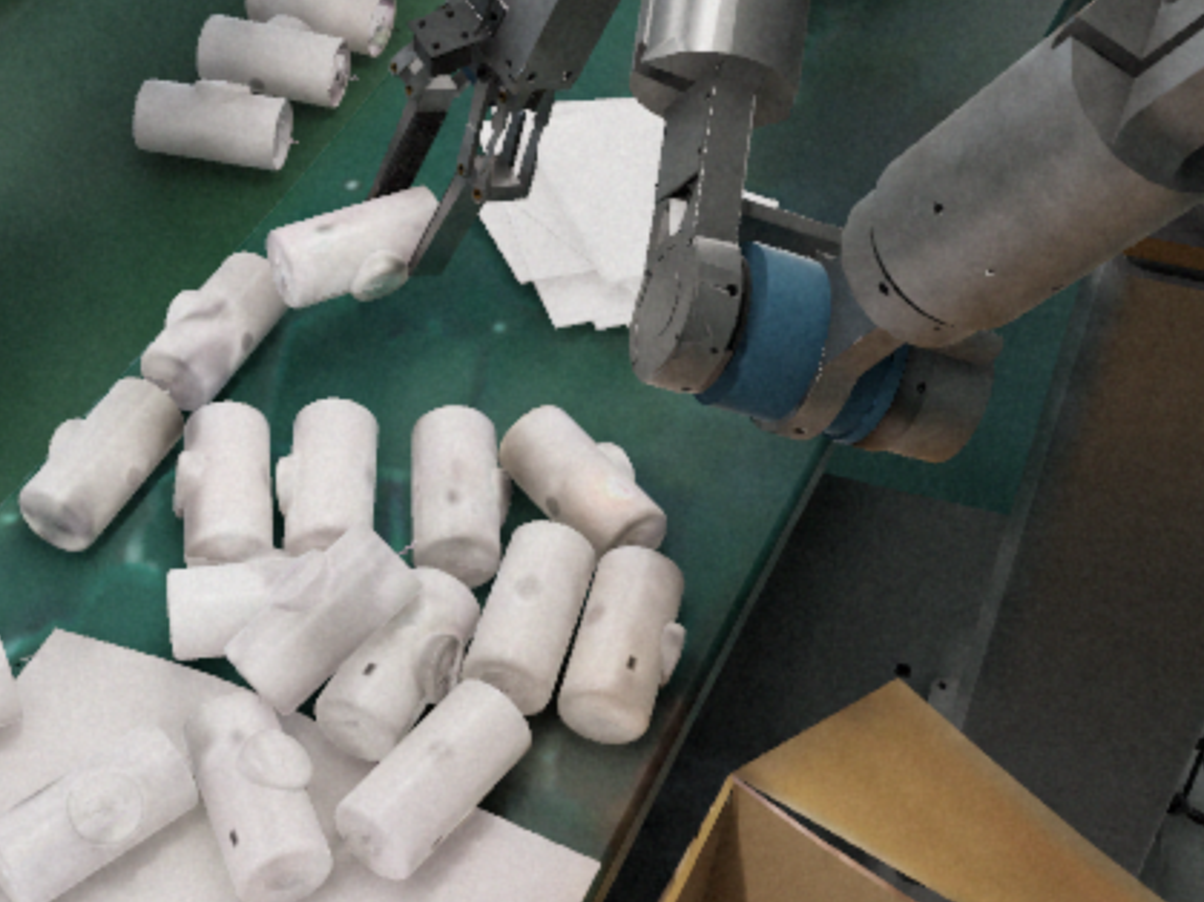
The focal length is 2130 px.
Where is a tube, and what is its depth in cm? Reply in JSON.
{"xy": [331, 242], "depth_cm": 115.2}
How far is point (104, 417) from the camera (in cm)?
112.7
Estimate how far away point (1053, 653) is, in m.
1.300
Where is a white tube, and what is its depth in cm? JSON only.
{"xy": [274, 64], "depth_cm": 137.6}
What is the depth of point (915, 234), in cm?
74.9
